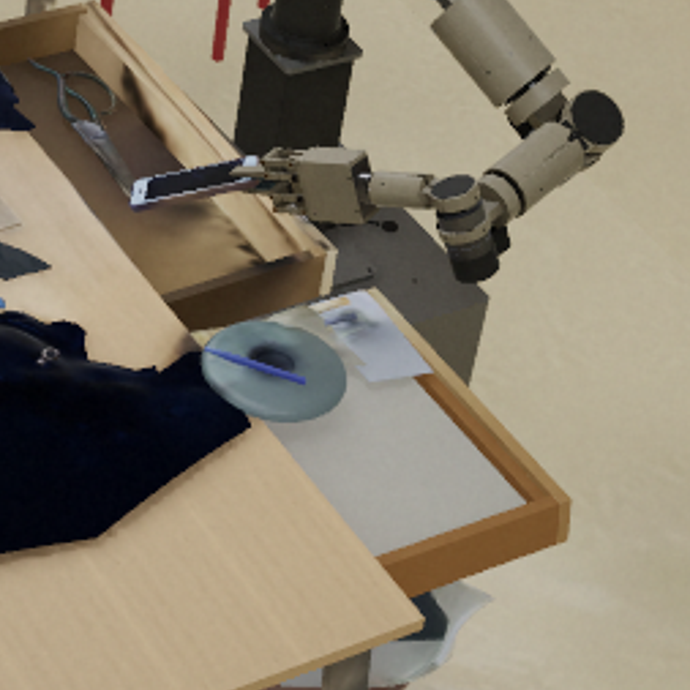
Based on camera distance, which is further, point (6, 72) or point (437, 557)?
point (6, 72)

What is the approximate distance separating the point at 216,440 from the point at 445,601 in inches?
26.03

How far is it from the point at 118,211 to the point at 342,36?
59.3 centimetres

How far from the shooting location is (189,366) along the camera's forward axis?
2.788 metres

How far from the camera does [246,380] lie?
2.773m

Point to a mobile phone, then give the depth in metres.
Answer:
(184, 184), 3.010 metres

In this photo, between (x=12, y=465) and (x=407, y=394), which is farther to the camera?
(x=407, y=394)

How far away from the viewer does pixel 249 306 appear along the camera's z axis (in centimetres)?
300.9

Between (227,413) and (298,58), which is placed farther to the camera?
(298,58)

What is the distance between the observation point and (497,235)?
113.14 inches

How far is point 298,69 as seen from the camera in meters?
3.541

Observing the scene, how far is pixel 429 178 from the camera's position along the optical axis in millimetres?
2833

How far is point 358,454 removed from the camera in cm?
277.7

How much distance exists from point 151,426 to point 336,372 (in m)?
0.251

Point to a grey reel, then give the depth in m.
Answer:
(285, 347), 2.831 m

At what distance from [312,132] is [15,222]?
80.6cm

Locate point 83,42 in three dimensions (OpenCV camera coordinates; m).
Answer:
(-0.369, -0.426, 3.388)

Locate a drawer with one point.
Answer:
(544, 522)

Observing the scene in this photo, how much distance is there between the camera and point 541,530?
9.006 feet

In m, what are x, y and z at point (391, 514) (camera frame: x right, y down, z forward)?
(0.052, 0.188, 2.708)
